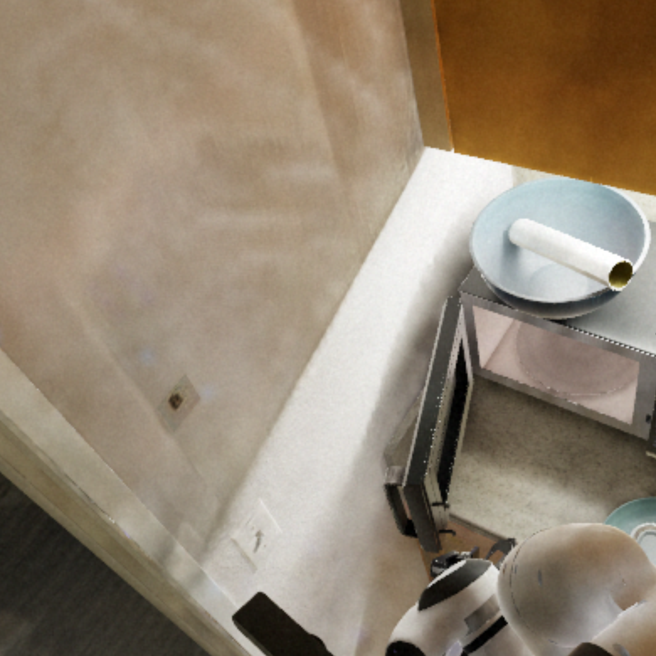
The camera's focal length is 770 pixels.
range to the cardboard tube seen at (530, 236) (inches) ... 51.6
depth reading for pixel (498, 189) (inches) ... 59.3
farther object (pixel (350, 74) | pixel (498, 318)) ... pixel (498, 318)
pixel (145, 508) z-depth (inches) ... 35.1
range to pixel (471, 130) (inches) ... 44.0
